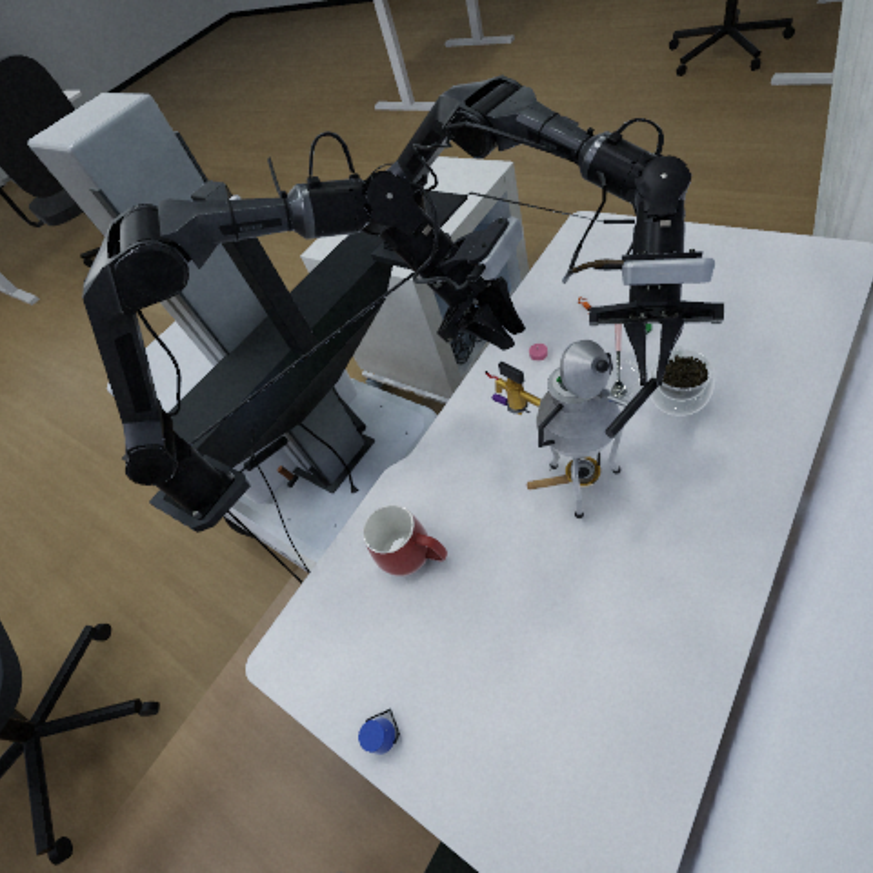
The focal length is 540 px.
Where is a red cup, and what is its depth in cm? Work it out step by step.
Pixel: (411, 542)
Edge pixels: (371, 513), (421, 567)
Size in the image = √((421 - 371)² + (567 - 513)²) = 74 px
True size ≈ 11.2 cm
Distance = focal length × true size / size in the image = 540 × 11.2 / 74 = 81.7 cm
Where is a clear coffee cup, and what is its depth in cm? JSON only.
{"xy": [681, 399], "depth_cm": 84.1}
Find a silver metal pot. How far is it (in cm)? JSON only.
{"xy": [575, 421], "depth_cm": 68.0}
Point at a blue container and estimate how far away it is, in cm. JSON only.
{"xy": [373, 735], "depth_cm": 69.7}
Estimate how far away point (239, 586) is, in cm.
180.3
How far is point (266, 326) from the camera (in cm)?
107.3
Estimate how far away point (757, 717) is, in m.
0.546
